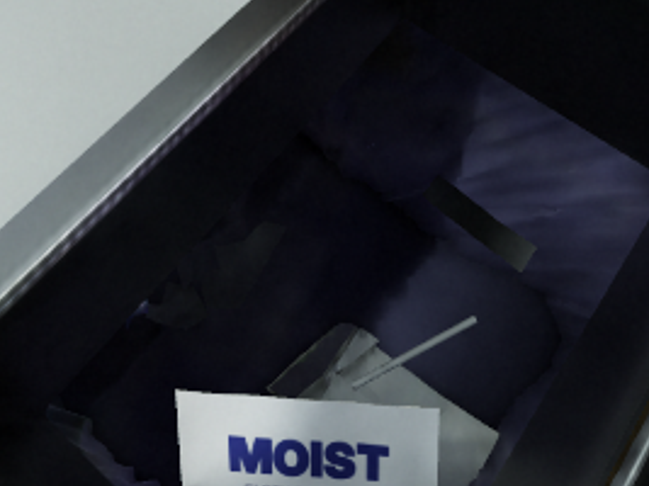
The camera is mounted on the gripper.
- Report the depth value at point (402, 258). Answer in inches. No need to be exact.
- Looks like 21 inches.
- Report the depth value at point (380, 95). Answer in inches. No need to be exact.
- Looks like 18 inches.
- Report the depth value at point (370, 66). Answer in inches. No need to be exact.
- Looks like 17 inches.
- Report the depth value at point (635, 390). Answer in inches. No need to be exact.
- Looks like 6 inches.
